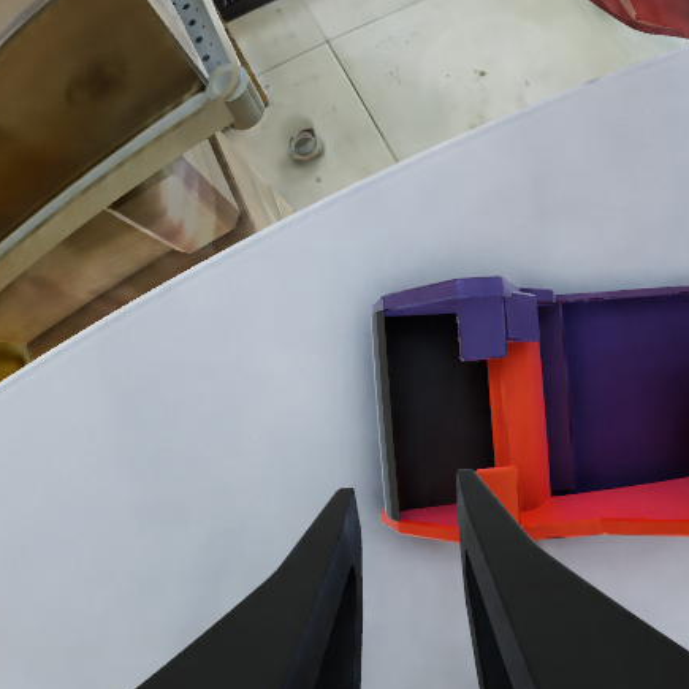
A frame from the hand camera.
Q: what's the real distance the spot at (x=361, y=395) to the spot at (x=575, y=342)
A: 7.1 centimetres
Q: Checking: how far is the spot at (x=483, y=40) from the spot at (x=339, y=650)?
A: Looks like 109.5 centimetres.
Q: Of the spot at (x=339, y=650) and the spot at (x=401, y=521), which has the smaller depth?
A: The spot at (x=339, y=650) is closer to the camera.
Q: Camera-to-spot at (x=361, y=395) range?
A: Looks like 18.7 centimetres.
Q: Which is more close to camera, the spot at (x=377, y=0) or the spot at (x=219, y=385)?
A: It looks like the spot at (x=219, y=385) is nearer.
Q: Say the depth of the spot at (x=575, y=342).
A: Roughly 17.6 centimetres.
